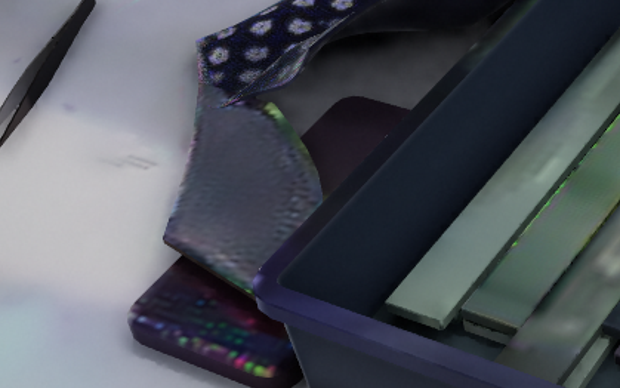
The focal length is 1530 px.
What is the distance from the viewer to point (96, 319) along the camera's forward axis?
587 millimetres

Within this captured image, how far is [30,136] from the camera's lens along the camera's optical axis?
68.8cm

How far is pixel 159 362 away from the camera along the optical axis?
563 millimetres

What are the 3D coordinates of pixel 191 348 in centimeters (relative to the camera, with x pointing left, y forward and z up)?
(4.2, 54.9, -5.5)

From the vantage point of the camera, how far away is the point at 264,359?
536 millimetres

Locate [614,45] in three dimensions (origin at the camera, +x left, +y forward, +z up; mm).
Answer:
(-128, 637, 63)

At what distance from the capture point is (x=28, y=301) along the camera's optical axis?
60.3cm

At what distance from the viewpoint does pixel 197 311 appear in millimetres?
562

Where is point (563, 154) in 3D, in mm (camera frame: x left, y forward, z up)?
(-98, 588, 15)

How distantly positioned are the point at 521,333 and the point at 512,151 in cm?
11.3

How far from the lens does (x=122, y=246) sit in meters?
0.618

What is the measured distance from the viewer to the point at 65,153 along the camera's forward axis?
67.4cm

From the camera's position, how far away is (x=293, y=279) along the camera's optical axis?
0.511m
